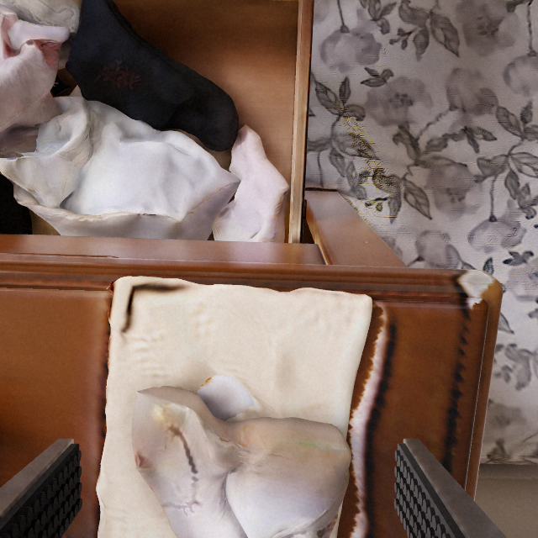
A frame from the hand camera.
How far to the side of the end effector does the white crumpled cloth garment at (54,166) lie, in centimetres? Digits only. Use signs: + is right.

-16.9

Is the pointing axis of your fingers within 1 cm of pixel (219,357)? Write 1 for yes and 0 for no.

0

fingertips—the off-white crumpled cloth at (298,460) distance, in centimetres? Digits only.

4.8

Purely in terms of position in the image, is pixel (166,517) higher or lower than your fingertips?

lower

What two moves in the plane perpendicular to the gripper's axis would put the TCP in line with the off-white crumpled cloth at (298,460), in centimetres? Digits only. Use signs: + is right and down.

(2.1, 1.8)

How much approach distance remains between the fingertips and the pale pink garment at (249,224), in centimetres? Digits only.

33.4

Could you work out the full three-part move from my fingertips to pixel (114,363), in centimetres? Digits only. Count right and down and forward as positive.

(-5.6, -1.6, 6.2)

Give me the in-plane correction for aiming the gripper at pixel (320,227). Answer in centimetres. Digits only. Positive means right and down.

(5.2, -7.5)

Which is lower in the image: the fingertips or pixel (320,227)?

the fingertips

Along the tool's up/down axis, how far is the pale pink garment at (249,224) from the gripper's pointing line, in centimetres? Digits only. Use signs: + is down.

-7.8

